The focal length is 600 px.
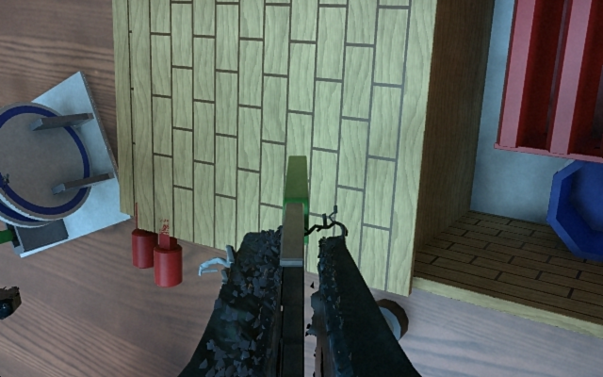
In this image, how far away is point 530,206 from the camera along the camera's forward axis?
1.216ft

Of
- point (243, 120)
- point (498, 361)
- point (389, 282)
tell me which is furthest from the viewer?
point (498, 361)

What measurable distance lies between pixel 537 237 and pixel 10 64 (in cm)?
55.3

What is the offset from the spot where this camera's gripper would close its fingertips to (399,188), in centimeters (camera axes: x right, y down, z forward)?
(4.4, -1.2, 15.8)

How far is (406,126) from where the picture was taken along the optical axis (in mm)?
256

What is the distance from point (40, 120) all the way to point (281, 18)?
0.332 meters

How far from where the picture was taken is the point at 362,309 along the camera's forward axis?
0.260 feet

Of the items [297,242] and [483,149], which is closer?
[297,242]

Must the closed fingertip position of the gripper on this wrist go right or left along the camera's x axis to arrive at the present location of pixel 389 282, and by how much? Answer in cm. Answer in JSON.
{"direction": "right", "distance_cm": 4.2}

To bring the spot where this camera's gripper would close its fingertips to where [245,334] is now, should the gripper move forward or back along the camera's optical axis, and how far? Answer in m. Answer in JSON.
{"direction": "back", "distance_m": 0.031}

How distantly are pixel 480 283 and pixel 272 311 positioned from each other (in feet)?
0.712

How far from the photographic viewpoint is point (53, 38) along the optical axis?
0.589 metres

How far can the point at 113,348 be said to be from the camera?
0.637m

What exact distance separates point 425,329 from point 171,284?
19.7 centimetres

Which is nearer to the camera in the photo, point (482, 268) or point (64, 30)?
point (482, 268)

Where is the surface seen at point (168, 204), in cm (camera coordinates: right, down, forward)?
(-7.4, 0.9, 33.1)

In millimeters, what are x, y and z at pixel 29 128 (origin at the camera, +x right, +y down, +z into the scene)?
(-242, -53, 533)

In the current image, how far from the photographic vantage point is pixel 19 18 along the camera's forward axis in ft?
2.002

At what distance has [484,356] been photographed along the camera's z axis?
41.6 cm

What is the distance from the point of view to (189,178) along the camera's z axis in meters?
0.320

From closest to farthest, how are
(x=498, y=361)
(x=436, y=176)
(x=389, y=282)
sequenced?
1. (x=389, y=282)
2. (x=436, y=176)
3. (x=498, y=361)

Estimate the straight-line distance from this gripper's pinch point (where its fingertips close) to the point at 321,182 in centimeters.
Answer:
17.7

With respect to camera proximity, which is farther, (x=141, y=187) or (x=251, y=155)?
(x=141, y=187)

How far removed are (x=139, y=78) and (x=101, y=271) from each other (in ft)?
1.164

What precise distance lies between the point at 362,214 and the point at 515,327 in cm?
18.9

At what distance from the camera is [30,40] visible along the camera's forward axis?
0.608 metres

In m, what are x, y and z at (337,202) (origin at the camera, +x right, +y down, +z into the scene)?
(0.017, 0.006, 0.279)
